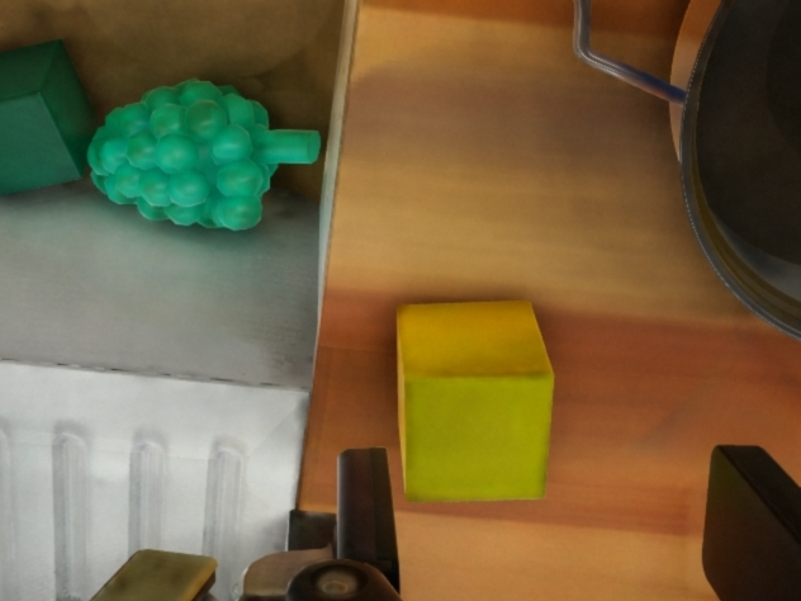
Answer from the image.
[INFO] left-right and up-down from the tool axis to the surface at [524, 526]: 1 inch to the right, then 2 inches down
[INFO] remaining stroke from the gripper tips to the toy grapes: 5 inches
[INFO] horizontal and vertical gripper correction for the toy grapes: 3 inches to the left, then 1 inch up
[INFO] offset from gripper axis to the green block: 5 inches to the left, then 2 inches up
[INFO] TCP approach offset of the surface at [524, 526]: 3 inches
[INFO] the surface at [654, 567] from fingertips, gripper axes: 2 inches to the right, then 3 inches down, then 3 inches forward
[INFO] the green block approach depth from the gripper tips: 5 inches
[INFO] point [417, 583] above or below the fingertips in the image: below
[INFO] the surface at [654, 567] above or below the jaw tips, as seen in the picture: below
